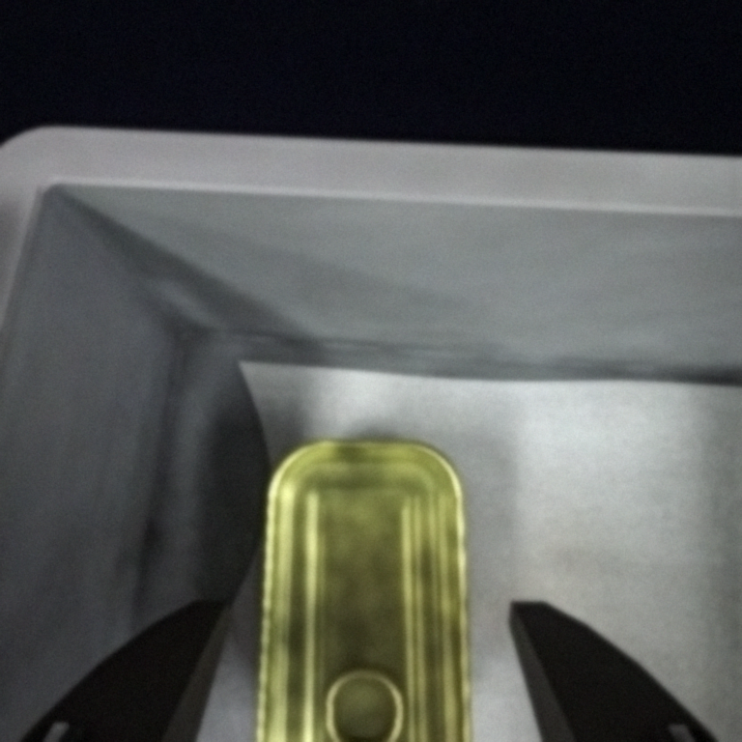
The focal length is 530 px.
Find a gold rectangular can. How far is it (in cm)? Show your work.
Pixel: (358, 624)
Edge pixels: (263, 590), (467, 590)
Span in pixels = 467 − 263 = 204 px
Real span ≈ 5.5 cm
Depth = focal length × real span / span in pixels = 530 × 5.5 / 204 = 14.3 cm
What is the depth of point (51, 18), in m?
0.257
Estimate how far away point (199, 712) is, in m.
0.117
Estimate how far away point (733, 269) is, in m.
0.132
